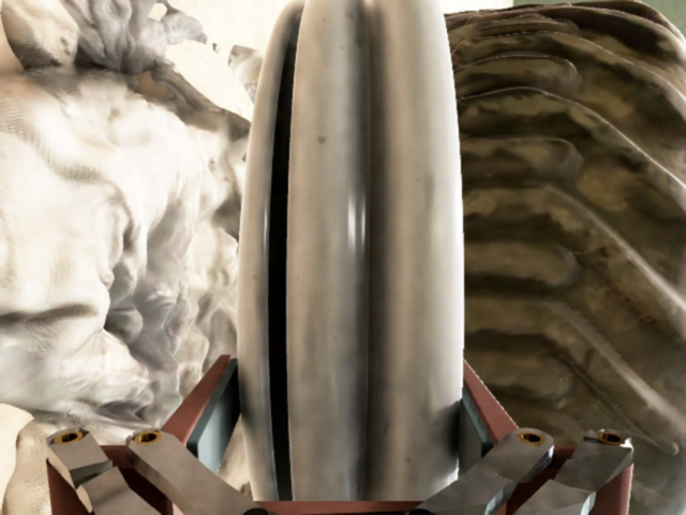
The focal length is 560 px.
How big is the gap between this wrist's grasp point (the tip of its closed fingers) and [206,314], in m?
0.202

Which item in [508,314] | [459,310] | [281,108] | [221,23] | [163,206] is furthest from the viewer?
[508,314]

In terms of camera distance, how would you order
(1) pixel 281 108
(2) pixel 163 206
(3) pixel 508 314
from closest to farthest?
(1) pixel 281 108 → (2) pixel 163 206 → (3) pixel 508 314

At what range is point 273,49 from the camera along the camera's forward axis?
20.4cm

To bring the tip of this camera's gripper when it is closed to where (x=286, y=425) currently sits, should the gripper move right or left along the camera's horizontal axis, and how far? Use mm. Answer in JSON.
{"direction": "left", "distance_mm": 19}

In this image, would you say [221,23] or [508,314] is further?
[508,314]

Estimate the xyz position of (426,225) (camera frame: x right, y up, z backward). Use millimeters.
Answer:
(24, 9, -161)

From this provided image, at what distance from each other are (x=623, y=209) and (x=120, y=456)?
0.490 meters

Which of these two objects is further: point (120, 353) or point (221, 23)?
point (221, 23)

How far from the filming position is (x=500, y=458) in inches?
4.74

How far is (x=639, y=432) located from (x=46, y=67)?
20.96 inches

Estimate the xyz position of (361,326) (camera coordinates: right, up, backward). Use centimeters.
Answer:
(0.6, -2.1, -16.9)

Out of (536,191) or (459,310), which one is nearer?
(459,310)

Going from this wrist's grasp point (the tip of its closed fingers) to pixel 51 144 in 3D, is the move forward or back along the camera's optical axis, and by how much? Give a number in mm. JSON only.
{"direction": "forward", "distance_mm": 44}

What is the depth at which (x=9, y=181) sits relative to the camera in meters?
0.245

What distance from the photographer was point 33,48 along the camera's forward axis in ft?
0.840

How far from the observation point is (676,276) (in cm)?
48.4

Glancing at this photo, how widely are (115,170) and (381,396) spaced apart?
0.178m

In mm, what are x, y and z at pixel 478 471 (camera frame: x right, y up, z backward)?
(28, -44, -115)

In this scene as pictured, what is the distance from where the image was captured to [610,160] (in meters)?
0.503

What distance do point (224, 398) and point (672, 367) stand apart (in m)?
0.457

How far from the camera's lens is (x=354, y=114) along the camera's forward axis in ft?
0.587

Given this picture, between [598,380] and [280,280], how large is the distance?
0.405 metres

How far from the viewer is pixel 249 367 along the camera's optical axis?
0.172 meters

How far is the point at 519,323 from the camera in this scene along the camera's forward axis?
1.667ft

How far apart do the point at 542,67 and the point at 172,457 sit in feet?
1.831

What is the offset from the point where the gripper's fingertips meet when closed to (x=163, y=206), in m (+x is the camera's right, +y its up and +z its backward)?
(-0.102, 0.072, -0.114)
